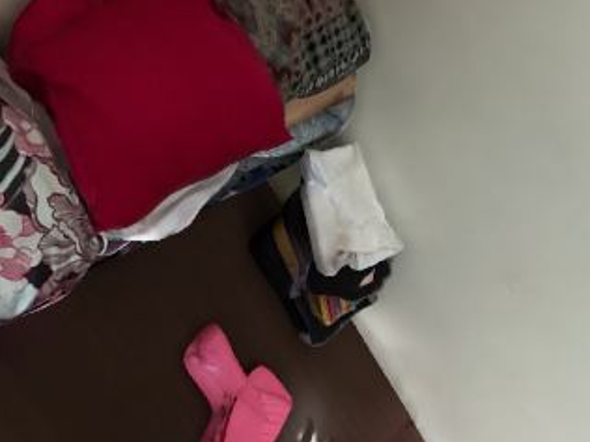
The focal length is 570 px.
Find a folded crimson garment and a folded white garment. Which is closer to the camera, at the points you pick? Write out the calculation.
Folded crimson garment: at (154, 43), depth ≈ 53.0 cm
Folded white garment: at (357, 222), depth ≈ 83.7 cm
Compare the depths: 53.0 < 83.7
Closer to the camera: folded crimson garment
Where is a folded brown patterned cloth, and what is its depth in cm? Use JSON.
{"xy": [303, 40], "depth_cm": 70.9}
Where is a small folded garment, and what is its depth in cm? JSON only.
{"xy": [322, 306], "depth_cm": 92.3}
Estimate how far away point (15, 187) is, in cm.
47.2
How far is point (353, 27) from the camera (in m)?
0.781
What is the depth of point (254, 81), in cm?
58.4
